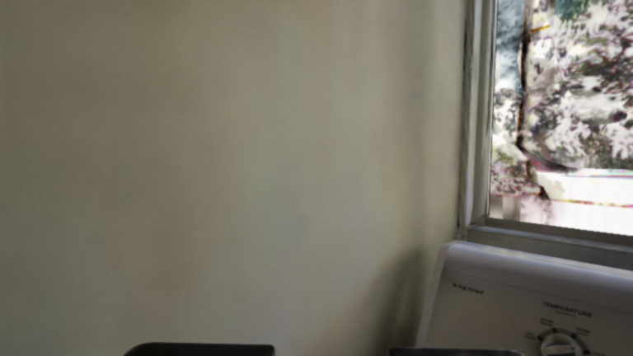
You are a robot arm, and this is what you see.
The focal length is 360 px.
Q1. What's the camera's distance to the point at (x=118, y=338)? Answer in centimeters. Reply in plain English.
A1. The point at (x=118, y=338) lies at roughly 27.2 centimetres from the camera.

Q2. What's the camera's distance to the point at (x=251, y=150)? Answer in centimeters. Reply in plain English.
A2. The point at (x=251, y=150) lies at roughly 35.3 centimetres from the camera.

Q3. What's the camera's distance to the point at (x=26, y=108)? Answer in centimeters. Reply in plain English.
A3. The point at (x=26, y=108) lies at roughly 22.6 centimetres from the camera.

Q4. What's the camera's distance to the point at (x=399, y=45)? Answer in centimeters. Reply in plain English.
A4. The point at (x=399, y=45) lies at roughly 53.9 centimetres from the camera.

Q5. What's the camera's distance to the point at (x=106, y=182)? Answer in centimeters. Reply in plain English.
A5. The point at (x=106, y=182) lies at roughly 26.1 centimetres from the camera.

Q6. What's the camera's distance to the point at (x=152, y=58)? Answer in centimeters. Reply in plain English.
A6. The point at (x=152, y=58) lies at roughly 28.0 centimetres from the camera.

